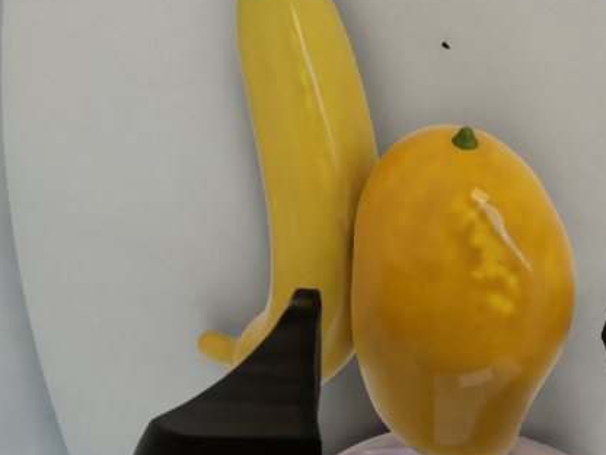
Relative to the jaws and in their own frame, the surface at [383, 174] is 2.8 centimeters to the left, 3.7 centimeters up and 0.7 centimeters forward.
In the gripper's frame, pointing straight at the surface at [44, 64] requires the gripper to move up.
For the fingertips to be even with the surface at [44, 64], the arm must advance 14.2 centimeters.
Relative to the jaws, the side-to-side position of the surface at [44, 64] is 19.7 centimeters to the left.
